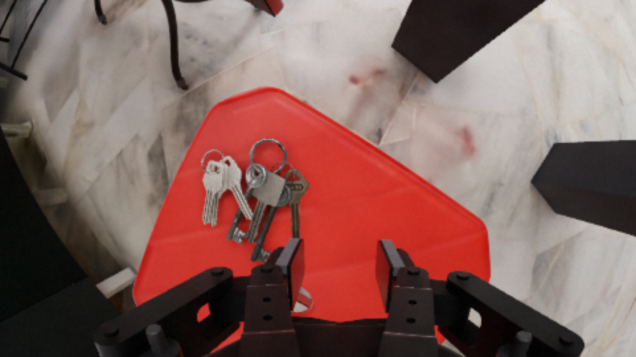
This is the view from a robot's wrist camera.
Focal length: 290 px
### Next target the keys at column 277, row 187: what gripper-frame move gets the fingertips there?
A) left: 4.5 cm, up: 2.8 cm and forward: 6.3 cm B) right: 4.5 cm, down: 2.8 cm and forward: 6.3 cm C) right: 4.5 cm, up: 2.8 cm and forward: 6.3 cm D) left: 4.5 cm, down: 2.8 cm and forward: 6.3 cm
A

